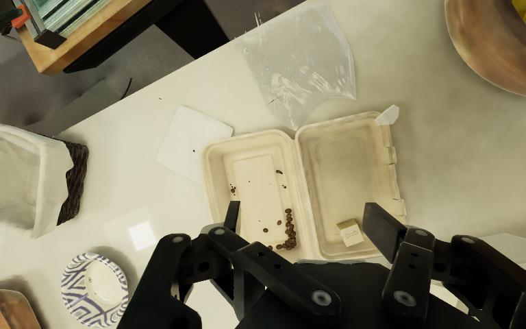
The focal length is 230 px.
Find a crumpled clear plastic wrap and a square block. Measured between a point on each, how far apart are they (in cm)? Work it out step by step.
Crumpled clear plastic wrap: pixel (317, 68), depth ~ 36.7 cm
Square block: pixel (350, 232), depth ~ 36.7 cm
Offset across the image ~ 26.7 cm
Depth offset = 36.7 - 36.7 = 0.0 cm
Distance = sqrt(offset across the image**2 + depth offset**2) = sqrt(26.7**2 + 0.0**2) = 26.7 cm
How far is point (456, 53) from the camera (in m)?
0.364
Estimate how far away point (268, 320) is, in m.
0.069
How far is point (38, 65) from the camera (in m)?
0.491
